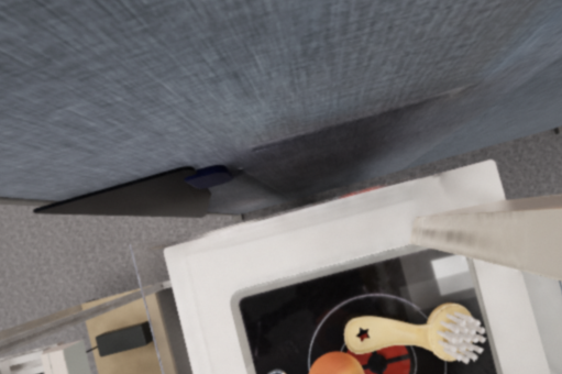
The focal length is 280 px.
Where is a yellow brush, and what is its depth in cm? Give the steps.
Pixel: (441, 328)
Opposite edges: (347, 323), (479, 335)
Apparent size = sqrt((479 - 347)**2 + (335 - 323)**2) = 133 px
True size ~ 9.4 cm
Distance from the camera = focal length * true size / apparent size = 280 * 9.4 / 133 = 19.8 cm
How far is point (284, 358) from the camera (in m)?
0.221
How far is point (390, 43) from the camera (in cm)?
16.7
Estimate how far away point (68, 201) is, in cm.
28.3
